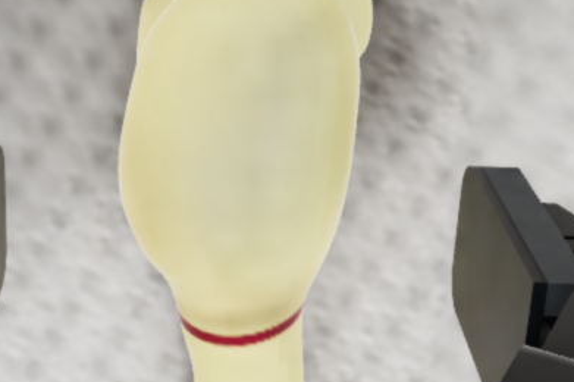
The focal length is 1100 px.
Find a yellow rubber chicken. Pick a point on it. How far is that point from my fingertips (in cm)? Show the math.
Where the fingertips would meet: pixel (231, 220), depth ≈ 15.5 cm
Yellow rubber chicken: pixel (231, 190), depth ≈ 17.2 cm
Ahead = object depth - fingertip depth = 17.2 - 15.5 = 1.7 cm
Right of the fingertips ≈ 0.0 cm
Down from the fingertips ≈ -0.3 cm
Total distance = √(ahead² + right² + down²) = √(1.7² + 0.0² + (-0.3)²) = 1.7 cm
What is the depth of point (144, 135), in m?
0.176
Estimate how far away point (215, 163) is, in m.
0.172
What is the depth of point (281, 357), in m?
0.200
